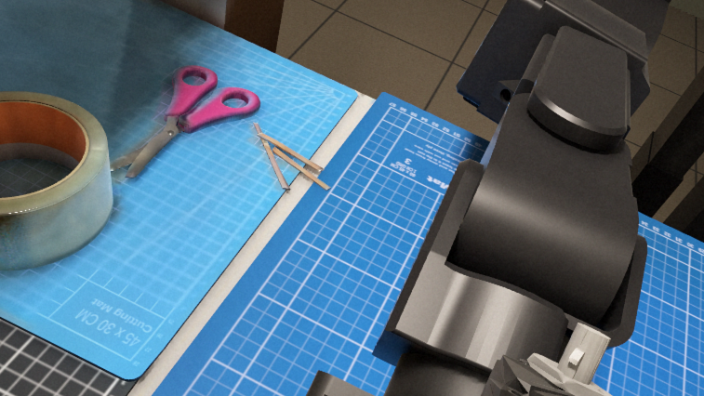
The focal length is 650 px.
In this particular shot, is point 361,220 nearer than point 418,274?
No

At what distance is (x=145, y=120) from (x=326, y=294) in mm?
186

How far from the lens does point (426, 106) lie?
1.788 metres

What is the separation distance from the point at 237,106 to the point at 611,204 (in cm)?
33.5

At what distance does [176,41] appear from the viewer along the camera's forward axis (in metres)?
0.536

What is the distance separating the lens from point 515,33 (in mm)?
398

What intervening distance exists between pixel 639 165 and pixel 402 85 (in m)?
1.040

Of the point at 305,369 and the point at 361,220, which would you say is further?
the point at 361,220

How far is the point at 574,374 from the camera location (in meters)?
0.134

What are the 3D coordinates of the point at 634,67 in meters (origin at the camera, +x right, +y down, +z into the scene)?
(0.171, -0.079, 0.380)

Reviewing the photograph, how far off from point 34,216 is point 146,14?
264mm

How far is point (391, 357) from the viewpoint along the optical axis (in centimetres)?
24.0

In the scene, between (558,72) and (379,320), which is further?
(379,320)

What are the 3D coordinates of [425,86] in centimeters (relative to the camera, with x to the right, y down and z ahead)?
(21.3, -32.1, 184.9)

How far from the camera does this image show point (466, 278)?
209 millimetres

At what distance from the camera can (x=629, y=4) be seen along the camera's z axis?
471 millimetres

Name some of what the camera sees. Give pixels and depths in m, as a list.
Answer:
- pink scissors [183,97]: 0.481 m

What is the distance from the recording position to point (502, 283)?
206mm
